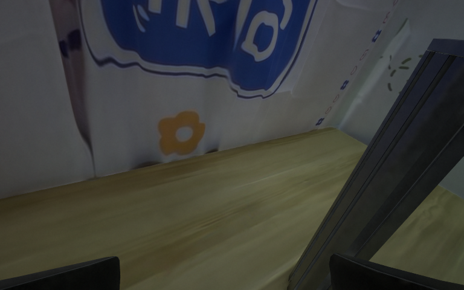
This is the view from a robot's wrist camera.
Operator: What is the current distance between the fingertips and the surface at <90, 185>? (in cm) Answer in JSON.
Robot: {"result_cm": 38.9}
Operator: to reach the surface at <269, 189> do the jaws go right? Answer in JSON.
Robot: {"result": true}
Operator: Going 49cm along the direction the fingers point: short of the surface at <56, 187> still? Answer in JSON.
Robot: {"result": false}
